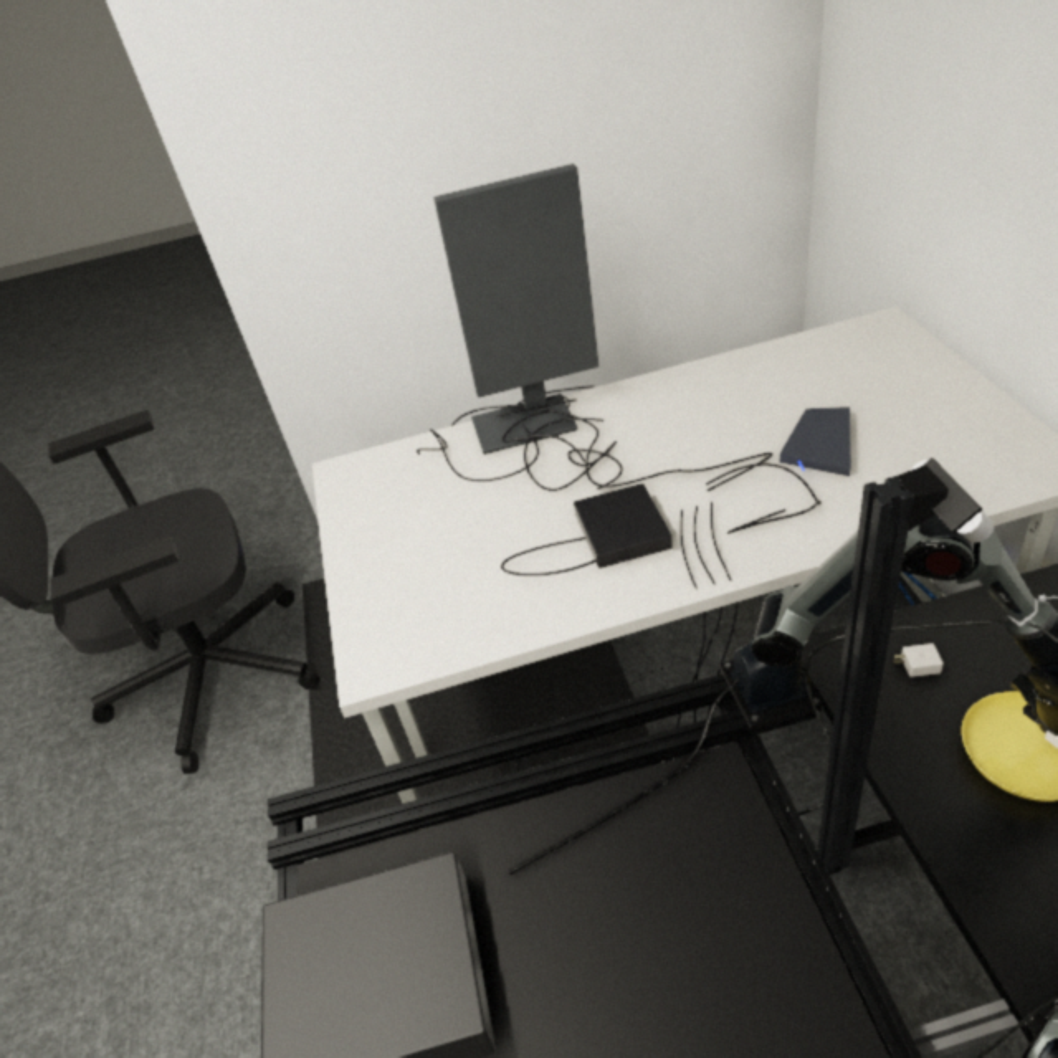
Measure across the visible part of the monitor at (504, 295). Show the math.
Real size ≈ 27.0 cm
Endpoints: (458, 306), (590, 277)
Size in the image = sqrt((590 - 458)^2 + (306 - 277)^2) = 135 px
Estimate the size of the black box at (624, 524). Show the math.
Real size ≈ 14.4 cm
Endpoints: (585, 535), (660, 514)
Size in the image = sqrt((660 - 585)^2 + (535 - 514)^2) = 78 px
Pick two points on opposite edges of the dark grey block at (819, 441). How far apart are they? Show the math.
Real size ≈ 12.0 cm
Endpoints: (786, 441), (851, 441)
Size in the image = 851 - 786 = 65 px
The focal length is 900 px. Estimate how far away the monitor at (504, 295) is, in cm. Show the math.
Distance from the camera = focal length * real size / size in the image = 900 * 27.0 / 135 = 180.0 cm
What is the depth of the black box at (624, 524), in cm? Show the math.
Distance from the camera = focal length * real size / size in the image = 900 * 14.4 / 78 = 166.2 cm
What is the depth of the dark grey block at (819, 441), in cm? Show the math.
Distance from the camera = focal length * real size / size in the image = 900 * 12.0 / 65 = 166.2 cm
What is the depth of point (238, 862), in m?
2.137
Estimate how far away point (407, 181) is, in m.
2.154
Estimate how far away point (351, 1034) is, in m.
1.039
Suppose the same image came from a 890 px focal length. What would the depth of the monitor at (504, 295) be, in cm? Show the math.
Distance from the camera = focal length * real size / size in the image = 890 * 27.0 / 135 = 178.0 cm
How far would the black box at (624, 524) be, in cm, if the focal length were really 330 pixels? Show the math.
Distance from the camera = focal length * real size / size in the image = 330 * 14.4 / 78 = 60.9 cm
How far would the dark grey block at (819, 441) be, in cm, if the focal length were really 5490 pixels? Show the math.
Distance from the camera = focal length * real size / size in the image = 5490 * 12.0 / 65 = 1013.5 cm
